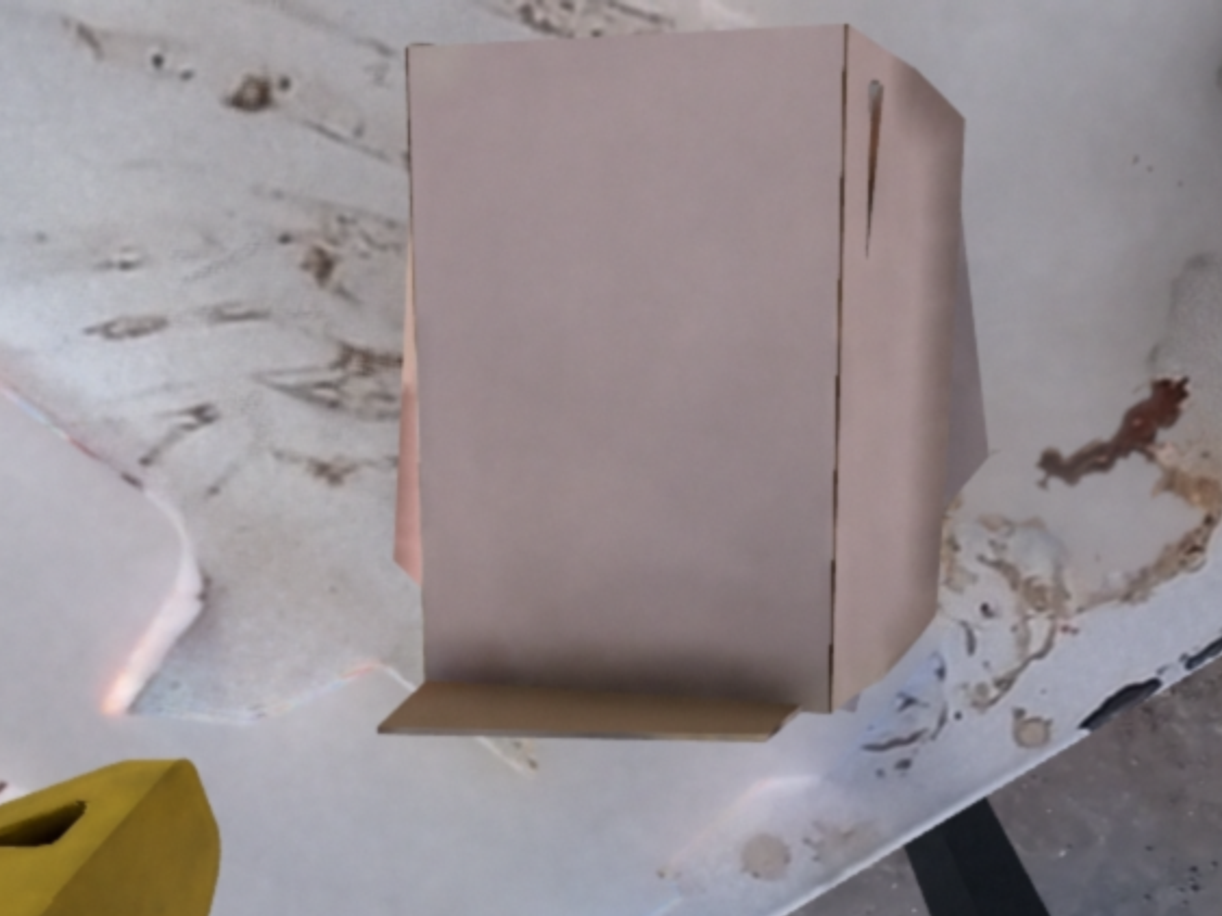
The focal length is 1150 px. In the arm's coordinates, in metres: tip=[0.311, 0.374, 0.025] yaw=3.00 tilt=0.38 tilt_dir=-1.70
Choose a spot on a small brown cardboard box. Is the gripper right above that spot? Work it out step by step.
Small brown cardboard box: at (713, 220)
Going straight down, the gripper lands at: (704, 567)
Offset right in the image ≈ 0.000 m
Offset up in the image ≈ 0.047 m
Image right, in the arm's axes = (cos(yaw), sin(yaw)) = (cos(3.00), sin(3.00)) = (-0.990, 0.141)
Image up, in the arm's axes = (-sin(yaw), cos(yaw)) = (-0.141, -0.990)
Move = offset right * image right + offset up * image up = 0.000 * (-0.990, 0.141) + 0.047 * (-0.141, -0.990) = (-0.007, -0.047) m
Goal = tip + move = (0.311, 0.374) + (-0.007, -0.047) = (0.304, 0.327) m
Length of the move = sqrt((-0.007)^2 + (-0.047)^2) = 0.048 m
Lined up (within 0.02 m)? 0.048 >= 0.02, so no
